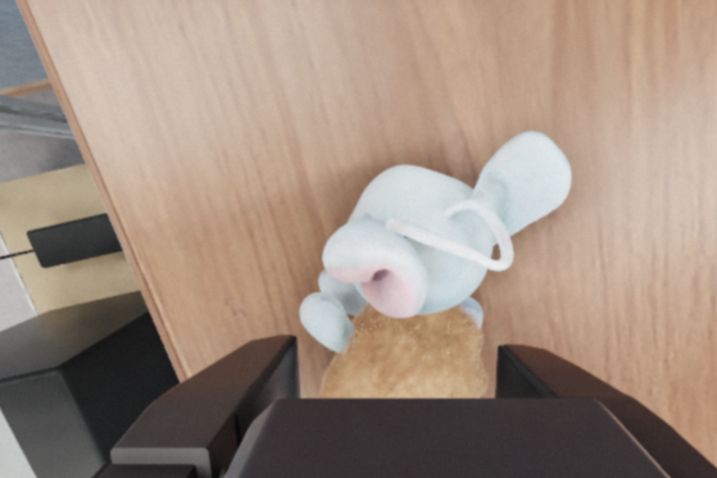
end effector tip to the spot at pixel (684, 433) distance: 11 cm
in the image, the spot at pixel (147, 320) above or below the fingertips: Above
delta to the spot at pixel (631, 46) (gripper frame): Right: 6 cm, up: 8 cm, forward: 2 cm
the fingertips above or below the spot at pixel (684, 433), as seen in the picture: Above
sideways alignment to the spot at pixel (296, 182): Left: 3 cm
